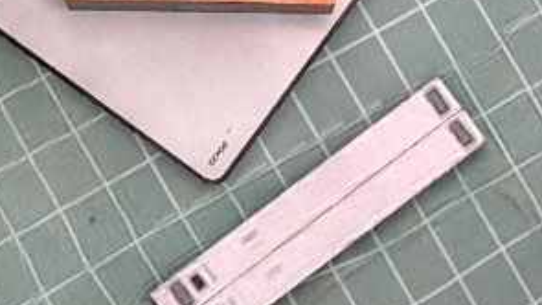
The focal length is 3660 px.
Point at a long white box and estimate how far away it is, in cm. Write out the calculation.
Position in the image: (254, 278)
Edge pixels: (294, 185), (342, 249)
Apparent size = sqrt((342 - 294)^2 + (249 - 185)^2) = 80 px
Real size: about 5.9 cm
Depth = focal length * real size / apparent size = 3660 * 5.9 / 80 = 269.9 cm
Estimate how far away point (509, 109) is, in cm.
272.4
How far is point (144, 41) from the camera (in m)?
2.73
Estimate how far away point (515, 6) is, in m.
2.73
